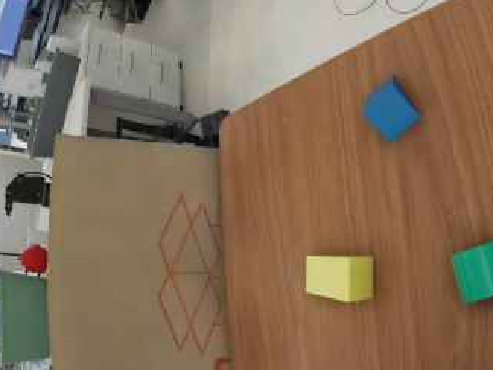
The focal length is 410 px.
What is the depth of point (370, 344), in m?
0.263
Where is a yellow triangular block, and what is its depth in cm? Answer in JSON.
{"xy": [326, 273], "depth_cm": 28.0}
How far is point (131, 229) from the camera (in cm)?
36.9
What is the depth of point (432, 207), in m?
0.248
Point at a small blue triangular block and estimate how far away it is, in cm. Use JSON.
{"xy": [387, 119], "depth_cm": 26.9}
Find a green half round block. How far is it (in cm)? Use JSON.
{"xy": [490, 279], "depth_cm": 19.8}
